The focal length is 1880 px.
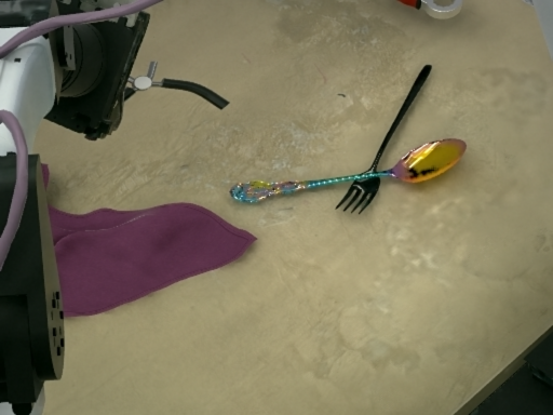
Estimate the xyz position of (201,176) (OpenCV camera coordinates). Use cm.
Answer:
(-6.5, -2.6, 161.4)

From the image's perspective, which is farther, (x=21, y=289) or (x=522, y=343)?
(x=522, y=343)

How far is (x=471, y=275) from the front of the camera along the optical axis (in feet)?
5.00

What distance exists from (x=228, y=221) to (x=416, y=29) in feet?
0.94

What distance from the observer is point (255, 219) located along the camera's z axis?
1.58 meters

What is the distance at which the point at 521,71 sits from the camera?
5.527 ft

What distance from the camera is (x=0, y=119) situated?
3.247 ft

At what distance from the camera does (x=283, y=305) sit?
1.51m

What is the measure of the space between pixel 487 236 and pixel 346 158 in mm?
149

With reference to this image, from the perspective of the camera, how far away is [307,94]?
1678 mm

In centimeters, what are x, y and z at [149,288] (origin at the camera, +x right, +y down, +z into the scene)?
(-10.3, 6.6, 152.9)

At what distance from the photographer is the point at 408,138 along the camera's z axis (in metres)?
1.63

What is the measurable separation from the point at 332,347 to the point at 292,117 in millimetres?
263

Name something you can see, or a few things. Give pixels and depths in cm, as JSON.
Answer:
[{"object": "black fork", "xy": [405, 105], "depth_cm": 165.3}, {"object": "iridescent rainbow spoon", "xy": [406, 170], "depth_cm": 159.7}, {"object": "purple napkin", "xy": [192, 239], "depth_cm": 156.4}]

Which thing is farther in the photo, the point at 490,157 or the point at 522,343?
the point at 490,157

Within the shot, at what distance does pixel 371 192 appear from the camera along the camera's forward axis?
158.8 cm

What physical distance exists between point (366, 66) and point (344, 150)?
4.28 inches

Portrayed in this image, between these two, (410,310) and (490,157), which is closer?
(410,310)
